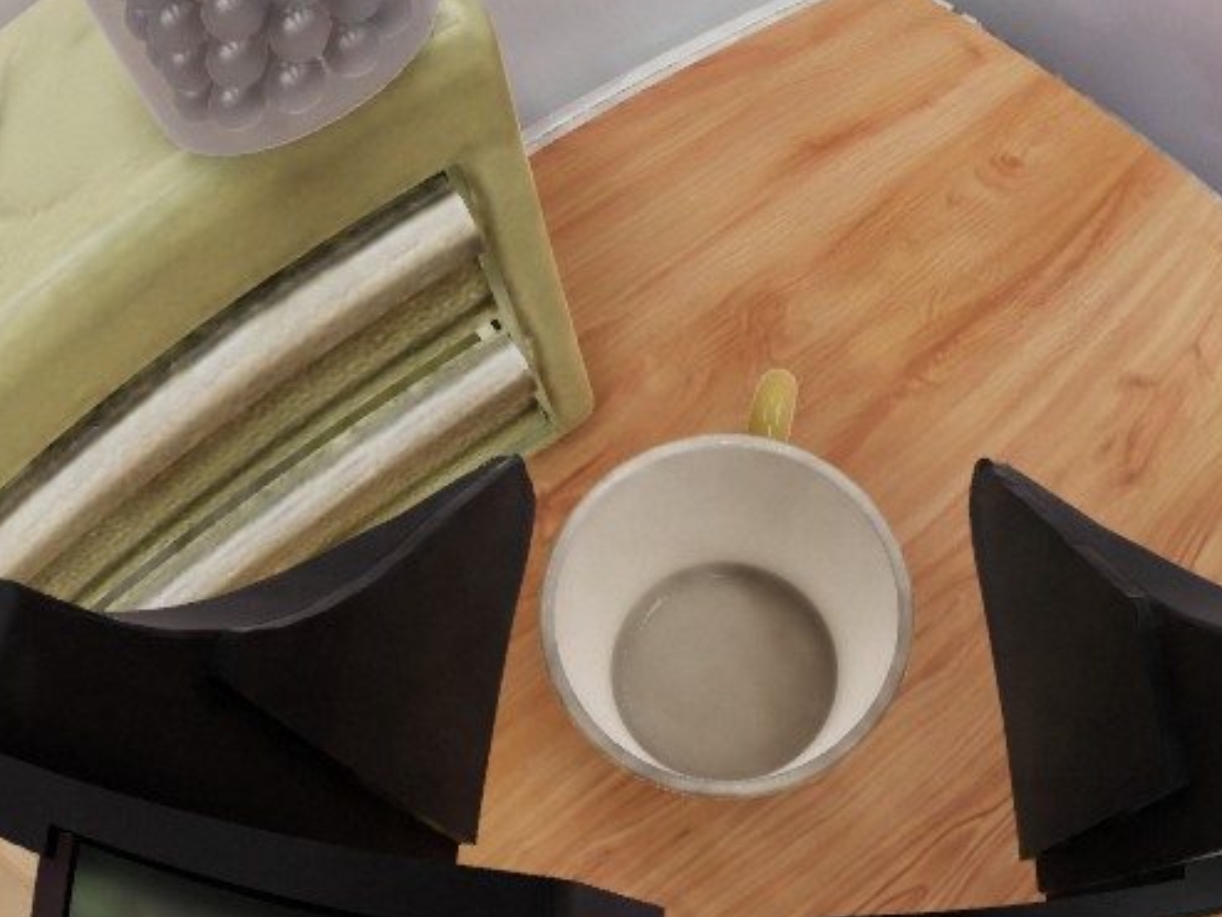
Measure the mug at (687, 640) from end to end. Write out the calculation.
Physical size ≈ 7.8 cm
Opposite edges: (570, 717), (882, 515)
Size in pixels = √((882 − 570)² + (717 − 515)²) = 372 px
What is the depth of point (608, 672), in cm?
23.4
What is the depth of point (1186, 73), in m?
0.376
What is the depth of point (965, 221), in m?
0.331
